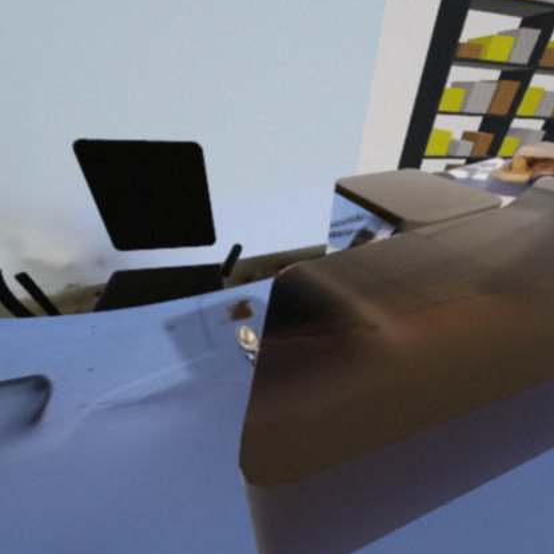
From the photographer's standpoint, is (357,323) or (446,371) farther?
(357,323)

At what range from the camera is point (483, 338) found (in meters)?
0.090

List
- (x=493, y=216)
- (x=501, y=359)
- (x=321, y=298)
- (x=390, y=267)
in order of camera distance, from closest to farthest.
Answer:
(x=501, y=359) < (x=321, y=298) < (x=390, y=267) < (x=493, y=216)

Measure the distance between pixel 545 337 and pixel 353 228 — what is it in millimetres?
177

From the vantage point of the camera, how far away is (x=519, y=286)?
11.7cm

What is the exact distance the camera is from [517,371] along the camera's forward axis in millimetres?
77

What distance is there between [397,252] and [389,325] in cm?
6.7

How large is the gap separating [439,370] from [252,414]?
0.195 feet

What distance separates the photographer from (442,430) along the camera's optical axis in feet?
0.226

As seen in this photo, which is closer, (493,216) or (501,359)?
(501,359)

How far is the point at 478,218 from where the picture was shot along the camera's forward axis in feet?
0.642

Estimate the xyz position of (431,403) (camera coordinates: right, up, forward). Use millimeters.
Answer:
(44, -36, 69)

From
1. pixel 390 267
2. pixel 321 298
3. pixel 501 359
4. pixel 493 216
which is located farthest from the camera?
pixel 493 216

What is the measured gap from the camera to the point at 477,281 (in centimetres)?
12.2

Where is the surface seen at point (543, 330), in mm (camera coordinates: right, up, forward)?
(104, -20, 92)

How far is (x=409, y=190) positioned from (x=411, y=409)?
0.233 m

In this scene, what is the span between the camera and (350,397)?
0.236 feet

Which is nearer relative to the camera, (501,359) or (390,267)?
(501,359)

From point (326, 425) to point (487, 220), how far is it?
0.210 meters

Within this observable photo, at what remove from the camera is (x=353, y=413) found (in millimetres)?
68

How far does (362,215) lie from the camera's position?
0.234m

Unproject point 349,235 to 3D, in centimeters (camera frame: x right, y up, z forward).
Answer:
(7.3, 4.1, 25.9)
